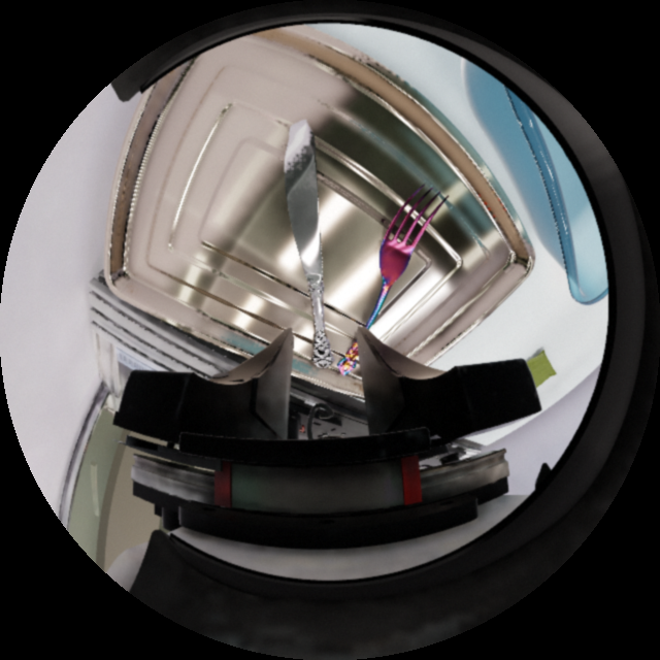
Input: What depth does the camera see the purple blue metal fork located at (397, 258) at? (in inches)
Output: Roughly 6.5 in.
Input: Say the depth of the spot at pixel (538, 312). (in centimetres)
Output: Roughly 21.7 cm.
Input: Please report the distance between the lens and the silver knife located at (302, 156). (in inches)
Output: Roughly 4.5 in.
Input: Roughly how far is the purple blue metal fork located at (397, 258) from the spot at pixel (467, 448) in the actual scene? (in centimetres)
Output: Roughly 79.1 cm.
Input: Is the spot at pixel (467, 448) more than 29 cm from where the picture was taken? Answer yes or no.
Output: Yes.
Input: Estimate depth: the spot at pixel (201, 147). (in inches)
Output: Roughly 4.0 in.
